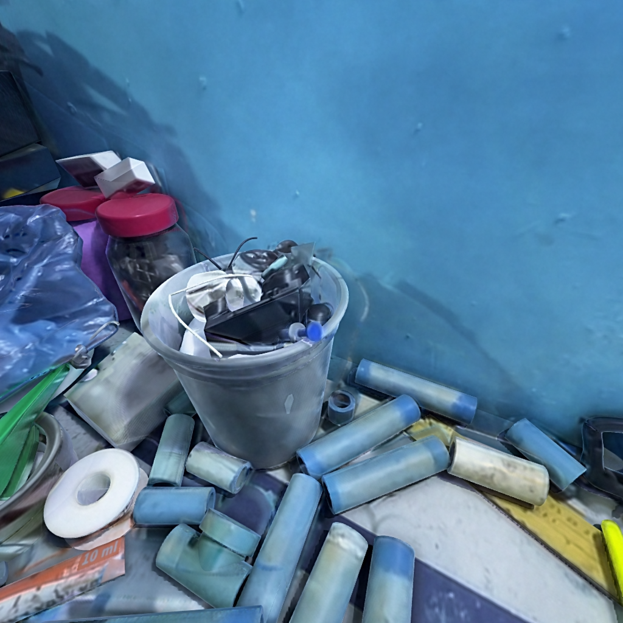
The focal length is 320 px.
What's the depth to the small white box located at (126, 178)? Roughly is fine.
Answer:
roughly 30 centimetres
camera to the short blue tube located at (178, 507) distance pls
Roughly is fine.
Answer:
roughly 20 centimetres
For this image, determine the depth of the long blue tube located at (300, 491). Roughly is fine.
Answer:
roughly 21 centimetres
From this vantage point, how far off is the orange packet located at (61, 586)? Roughly is fine.
Answer:
roughly 18 centimetres
Depth to the blue-green pipe tee located at (203, 564), please. Roughly is fine.
Answer:
roughly 18 centimetres
Tell me the distance from the viewpoint to pixel (582, 33). Roughly is fine.
Answer:
roughly 14 centimetres
